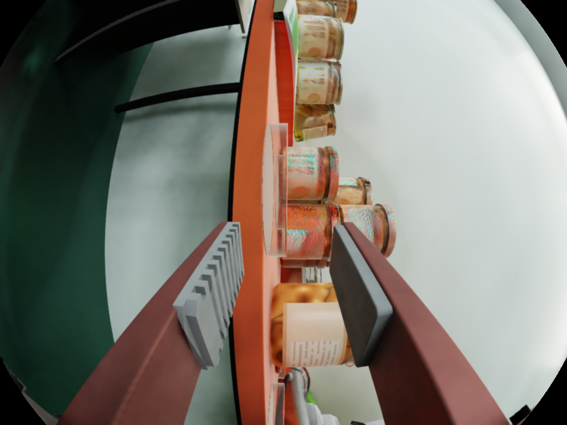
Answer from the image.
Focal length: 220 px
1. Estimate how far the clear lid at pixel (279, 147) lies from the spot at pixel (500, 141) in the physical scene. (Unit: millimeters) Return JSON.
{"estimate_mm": 1359}
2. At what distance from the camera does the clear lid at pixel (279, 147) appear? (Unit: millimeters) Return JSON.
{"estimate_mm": 104}
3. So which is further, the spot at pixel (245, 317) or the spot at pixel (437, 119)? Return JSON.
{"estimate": "spot at pixel (437, 119)"}
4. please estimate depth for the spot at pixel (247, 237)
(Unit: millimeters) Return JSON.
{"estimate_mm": 120}
